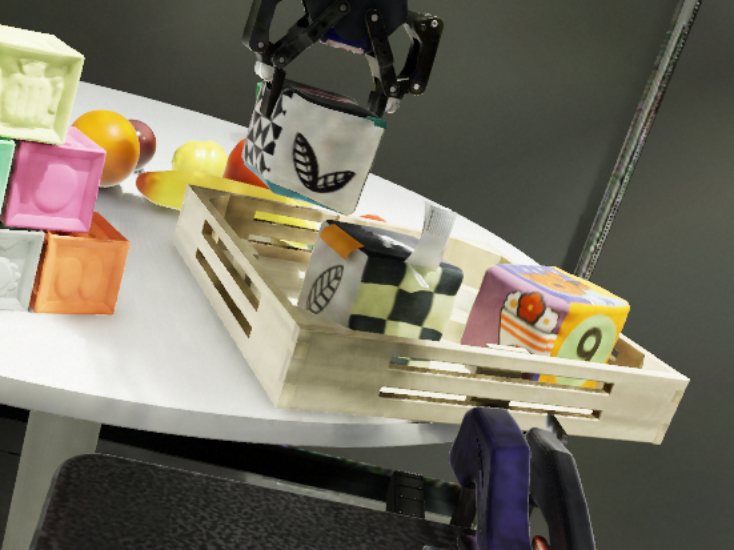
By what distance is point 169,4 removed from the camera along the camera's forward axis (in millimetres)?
1522

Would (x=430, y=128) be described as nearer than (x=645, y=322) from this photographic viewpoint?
Yes

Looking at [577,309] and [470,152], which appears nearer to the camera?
[577,309]

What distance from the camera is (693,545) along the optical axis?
1.97m

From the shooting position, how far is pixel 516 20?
1606 mm

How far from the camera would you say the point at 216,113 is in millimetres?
1587

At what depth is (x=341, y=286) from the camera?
24.44 inches

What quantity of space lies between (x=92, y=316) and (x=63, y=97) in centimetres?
14.3

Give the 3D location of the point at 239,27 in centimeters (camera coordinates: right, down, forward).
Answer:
(-20.9, -40.3, 154.8)

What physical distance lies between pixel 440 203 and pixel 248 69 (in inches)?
15.96

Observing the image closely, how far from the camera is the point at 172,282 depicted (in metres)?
0.69

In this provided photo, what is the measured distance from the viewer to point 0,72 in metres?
0.50

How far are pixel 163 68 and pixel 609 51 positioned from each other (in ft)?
2.46

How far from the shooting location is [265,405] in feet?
1.80

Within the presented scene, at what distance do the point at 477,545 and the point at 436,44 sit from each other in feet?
1.46

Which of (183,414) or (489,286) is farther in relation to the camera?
(489,286)

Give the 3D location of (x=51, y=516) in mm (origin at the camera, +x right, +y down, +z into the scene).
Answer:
(-116, 88, 341)
